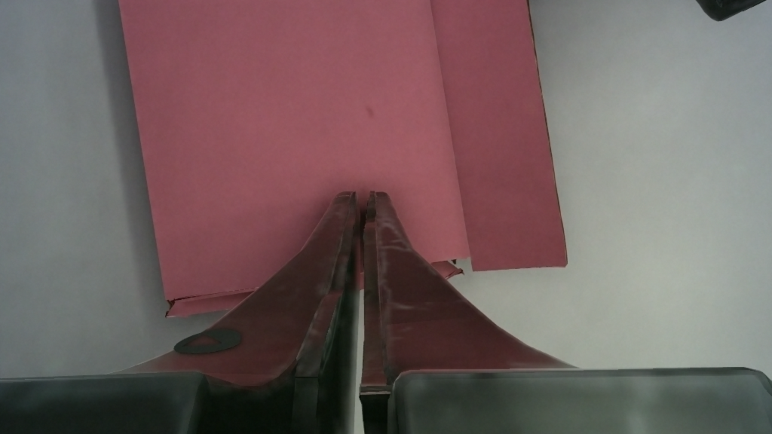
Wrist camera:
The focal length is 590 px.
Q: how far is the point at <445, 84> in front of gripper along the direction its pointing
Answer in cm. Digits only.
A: 2.5
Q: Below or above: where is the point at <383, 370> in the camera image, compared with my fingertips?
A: below
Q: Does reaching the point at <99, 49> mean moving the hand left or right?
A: left
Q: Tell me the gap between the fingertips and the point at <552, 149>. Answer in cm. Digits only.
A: 7.6
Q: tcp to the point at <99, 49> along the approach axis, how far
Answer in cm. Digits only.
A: 6.0
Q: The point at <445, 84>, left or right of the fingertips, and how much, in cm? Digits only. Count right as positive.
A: +2.2
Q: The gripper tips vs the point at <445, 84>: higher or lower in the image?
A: lower
